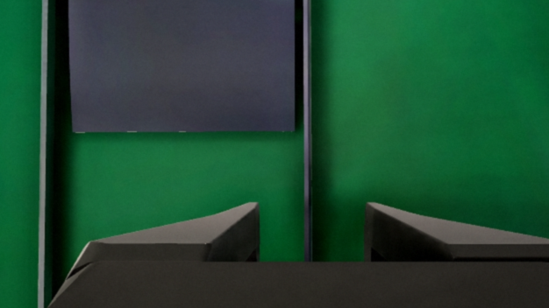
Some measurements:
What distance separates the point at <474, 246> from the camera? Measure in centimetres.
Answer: 9.2 centimetres.
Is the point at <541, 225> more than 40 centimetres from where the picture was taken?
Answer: No.
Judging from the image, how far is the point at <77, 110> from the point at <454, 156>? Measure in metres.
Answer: 0.111 metres.
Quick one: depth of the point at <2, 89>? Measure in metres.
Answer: 0.194 metres.
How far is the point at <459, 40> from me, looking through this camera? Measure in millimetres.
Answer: 192 millimetres.
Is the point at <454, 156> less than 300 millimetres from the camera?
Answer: Yes.
